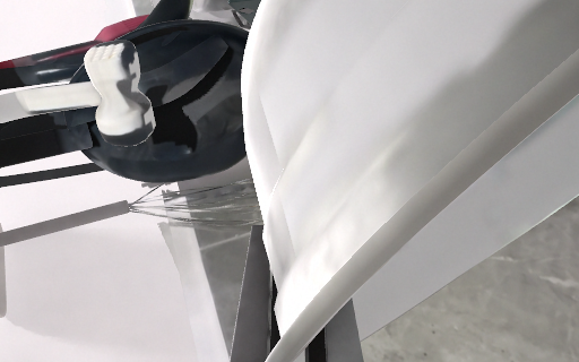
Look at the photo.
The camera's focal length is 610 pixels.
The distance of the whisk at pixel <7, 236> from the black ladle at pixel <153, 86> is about 227 mm.
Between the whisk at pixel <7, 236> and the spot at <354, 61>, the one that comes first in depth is the spot at <354, 61>.
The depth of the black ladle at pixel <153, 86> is 521 mm.
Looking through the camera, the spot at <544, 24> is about 70 mm away.
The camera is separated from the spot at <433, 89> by 80 mm.
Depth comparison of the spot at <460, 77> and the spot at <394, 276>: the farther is the spot at <394, 276>.
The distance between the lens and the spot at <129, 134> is 465 mm.
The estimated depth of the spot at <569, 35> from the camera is 67 mm.
